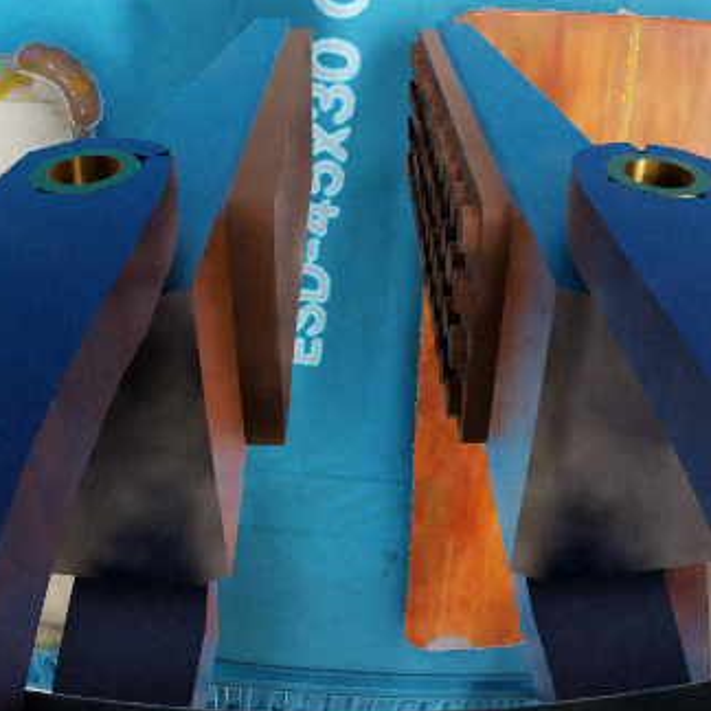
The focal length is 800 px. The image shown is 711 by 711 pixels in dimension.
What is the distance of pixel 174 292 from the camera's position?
1.52 inches

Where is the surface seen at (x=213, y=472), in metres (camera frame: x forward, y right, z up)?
(0.046, -0.008, -0.007)

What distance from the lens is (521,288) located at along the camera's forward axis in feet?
0.157

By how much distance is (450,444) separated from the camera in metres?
0.163

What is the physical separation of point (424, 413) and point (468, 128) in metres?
0.102

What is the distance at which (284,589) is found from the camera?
207 millimetres

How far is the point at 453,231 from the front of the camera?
6.1cm

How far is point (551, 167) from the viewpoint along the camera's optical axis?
0.052 meters

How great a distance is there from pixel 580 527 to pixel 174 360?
2.7 centimetres

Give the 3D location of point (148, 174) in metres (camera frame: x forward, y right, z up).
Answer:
(0.039, -0.011, 0.009)

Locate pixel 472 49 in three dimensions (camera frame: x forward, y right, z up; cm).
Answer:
(8.0, 1.2, 3.2)

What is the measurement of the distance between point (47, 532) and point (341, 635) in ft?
0.686

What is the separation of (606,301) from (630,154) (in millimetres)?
12

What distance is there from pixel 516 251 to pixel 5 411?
1.33 inches

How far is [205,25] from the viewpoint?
12.5 centimetres

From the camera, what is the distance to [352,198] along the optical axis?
0.143m

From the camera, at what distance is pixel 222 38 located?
0.413ft
